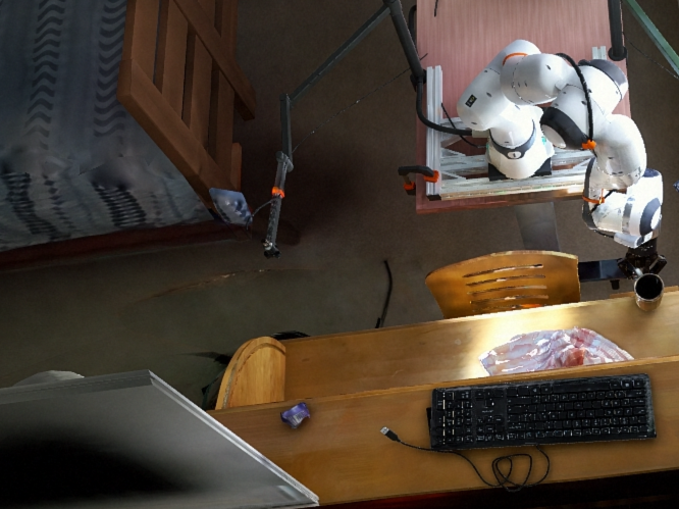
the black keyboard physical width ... 0.14m
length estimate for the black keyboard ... 0.45m
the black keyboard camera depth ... 2.02m
